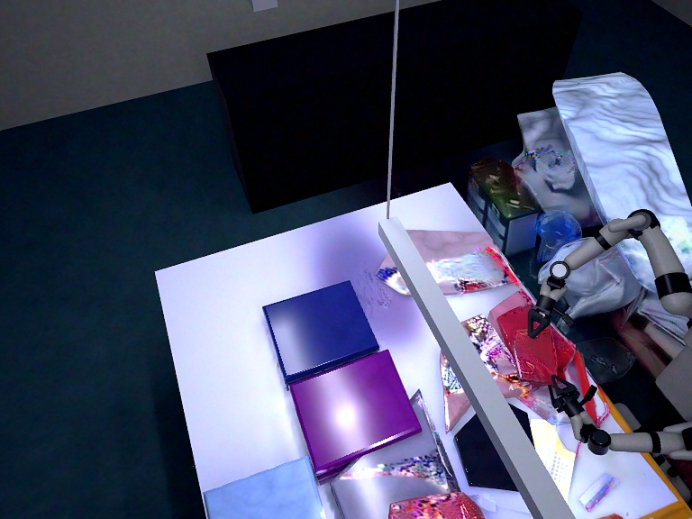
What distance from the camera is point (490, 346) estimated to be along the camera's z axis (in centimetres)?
200.3

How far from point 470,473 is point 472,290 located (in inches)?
29.27

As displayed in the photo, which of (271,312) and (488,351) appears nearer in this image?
(488,351)

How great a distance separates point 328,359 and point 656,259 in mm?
1115

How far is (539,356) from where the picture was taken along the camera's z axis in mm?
1951

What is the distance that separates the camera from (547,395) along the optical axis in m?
1.99

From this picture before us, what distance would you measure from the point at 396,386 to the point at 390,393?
0.112 feet

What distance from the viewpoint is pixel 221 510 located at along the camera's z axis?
1.56 meters

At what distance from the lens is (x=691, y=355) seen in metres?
1.69

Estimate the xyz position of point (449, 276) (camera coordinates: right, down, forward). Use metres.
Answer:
(0.432, 0.070, 2.311)

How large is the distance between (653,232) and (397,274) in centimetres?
97.5

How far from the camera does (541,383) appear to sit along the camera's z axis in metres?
1.92

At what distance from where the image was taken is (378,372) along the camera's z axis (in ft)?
6.29

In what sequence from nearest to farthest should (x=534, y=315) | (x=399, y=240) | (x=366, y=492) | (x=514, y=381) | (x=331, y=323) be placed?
(x=399, y=240) → (x=366, y=492) → (x=534, y=315) → (x=514, y=381) → (x=331, y=323)

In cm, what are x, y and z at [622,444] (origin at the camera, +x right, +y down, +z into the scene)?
(86.7, 58.1, 173.1)

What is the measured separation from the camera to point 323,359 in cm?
200.9

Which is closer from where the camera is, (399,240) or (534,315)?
(399,240)
